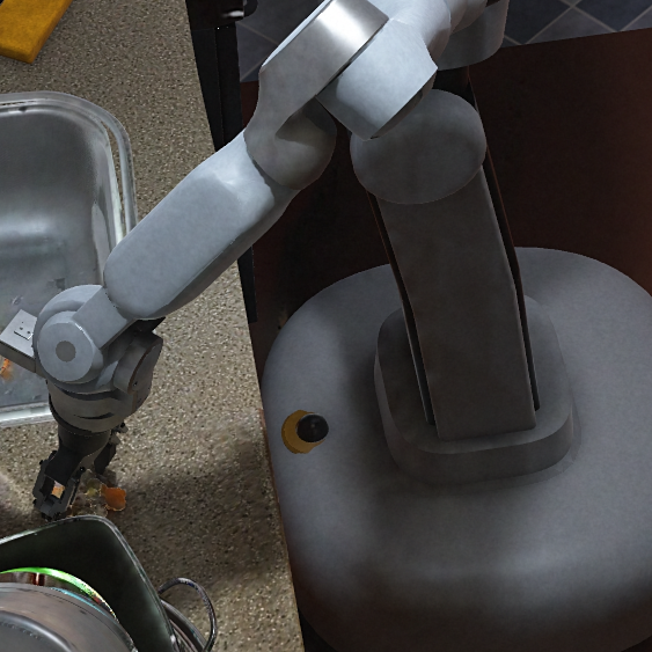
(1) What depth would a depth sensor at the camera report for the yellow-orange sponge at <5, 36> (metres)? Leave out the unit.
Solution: 3.20
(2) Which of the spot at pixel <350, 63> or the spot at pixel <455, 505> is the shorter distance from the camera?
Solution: spot at pixel <350, 63>
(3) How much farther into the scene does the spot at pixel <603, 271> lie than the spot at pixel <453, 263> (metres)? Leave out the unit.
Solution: 0.54
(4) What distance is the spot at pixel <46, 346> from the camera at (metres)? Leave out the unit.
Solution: 2.56
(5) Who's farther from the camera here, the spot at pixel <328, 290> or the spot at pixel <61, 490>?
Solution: spot at pixel <328, 290>
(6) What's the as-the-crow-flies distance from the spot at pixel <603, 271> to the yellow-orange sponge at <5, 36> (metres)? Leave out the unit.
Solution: 0.98
